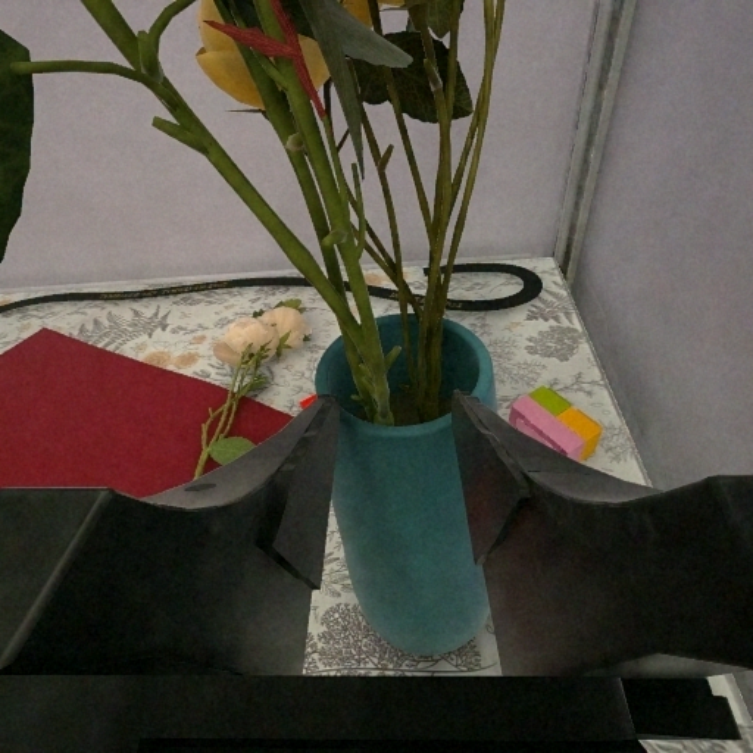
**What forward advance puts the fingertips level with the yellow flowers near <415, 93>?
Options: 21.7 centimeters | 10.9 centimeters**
10.9 centimeters

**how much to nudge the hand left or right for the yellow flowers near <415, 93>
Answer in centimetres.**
right by 0.9 centimeters

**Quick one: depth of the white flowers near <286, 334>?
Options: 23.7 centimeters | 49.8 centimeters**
49.8 centimeters

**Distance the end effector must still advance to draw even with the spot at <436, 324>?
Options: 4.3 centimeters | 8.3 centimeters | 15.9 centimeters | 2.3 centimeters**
4.3 centimeters

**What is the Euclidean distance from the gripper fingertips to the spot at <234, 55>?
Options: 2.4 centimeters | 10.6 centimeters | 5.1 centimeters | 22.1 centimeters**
10.6 centimeters

